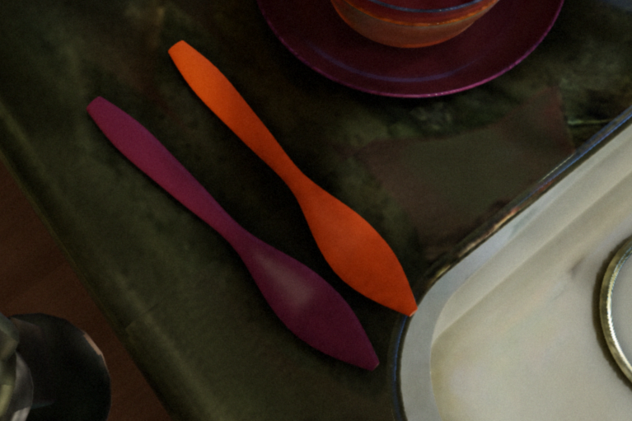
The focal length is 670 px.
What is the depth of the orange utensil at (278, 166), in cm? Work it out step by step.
True size ≈ 21.0 cm
Edge pixels: (171, 47), (412, 314)
Size in the image = √((412 − 171)² + (314 − 47)²) = 360 px
Distance from the camera = focal length × true size ÷ size in the image = 670 × 21.0 ÷ 360 = 39.1 cm
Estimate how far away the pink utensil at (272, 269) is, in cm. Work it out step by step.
True size ≈ 22.0 cm
Edge pixels: (99, 96), (373, 370)
Size in the image = √((373 − 99)² + (370 − 96)²) = 387 px
Distance from the camera = focal length × true size ÷ size in the image = 670 × 22.0 ÷ 387 = 38.1 cm
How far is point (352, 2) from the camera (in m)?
0.37
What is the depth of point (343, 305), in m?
0.36
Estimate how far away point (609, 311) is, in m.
0.54
